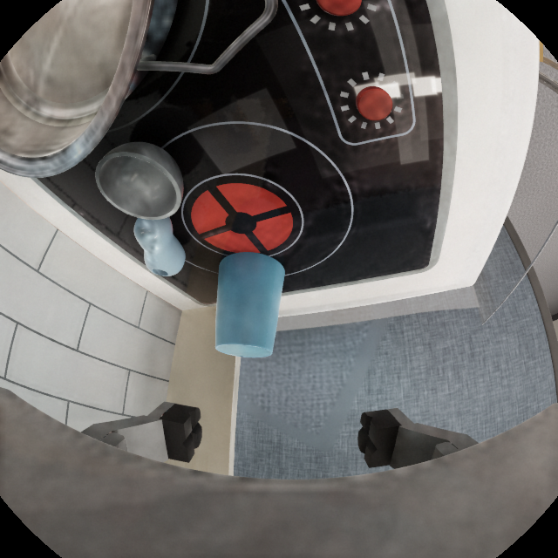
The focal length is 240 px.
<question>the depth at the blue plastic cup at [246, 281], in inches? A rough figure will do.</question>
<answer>about 5 in</answer>
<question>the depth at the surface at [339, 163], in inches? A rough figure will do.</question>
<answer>about 3 in</answer>
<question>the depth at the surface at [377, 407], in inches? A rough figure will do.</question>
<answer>about 9 in</answer>
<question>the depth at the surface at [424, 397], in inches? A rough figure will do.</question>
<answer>about 8 in</answer>
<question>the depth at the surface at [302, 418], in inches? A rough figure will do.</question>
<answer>about 10 in</answer>
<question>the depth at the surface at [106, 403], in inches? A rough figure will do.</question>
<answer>about 5 in</answer>
